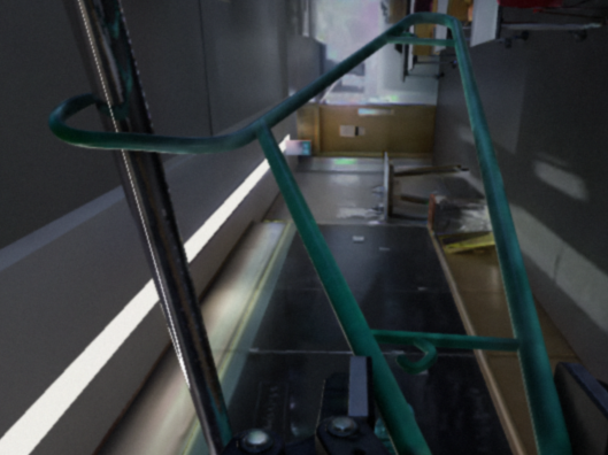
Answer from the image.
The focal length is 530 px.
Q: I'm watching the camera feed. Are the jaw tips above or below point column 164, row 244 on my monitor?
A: below
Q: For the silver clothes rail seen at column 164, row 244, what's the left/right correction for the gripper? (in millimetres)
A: left 152 millimetres
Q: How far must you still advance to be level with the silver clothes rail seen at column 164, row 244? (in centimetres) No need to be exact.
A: approximately 18 centimetres
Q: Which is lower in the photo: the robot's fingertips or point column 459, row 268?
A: the robot's fingertips
